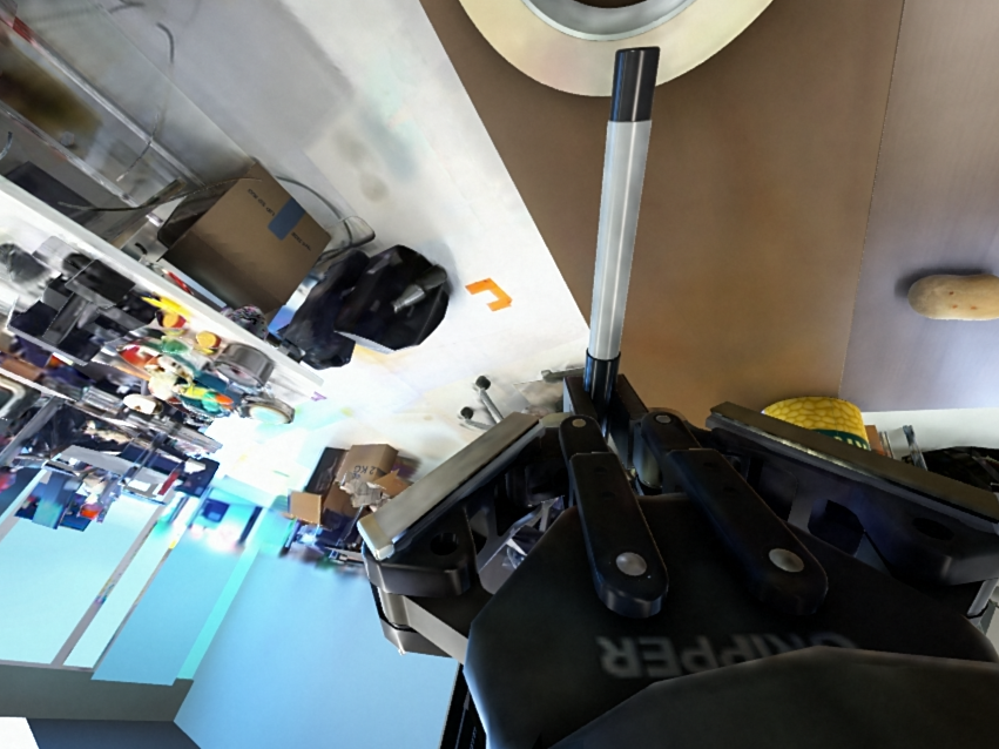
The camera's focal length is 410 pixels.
| the potato at (932, 303) sideways distance from gripper | 0.304 meters right |
| the potato at (932, 303) offset from fingertips along pointing direction | 0.175 meters |
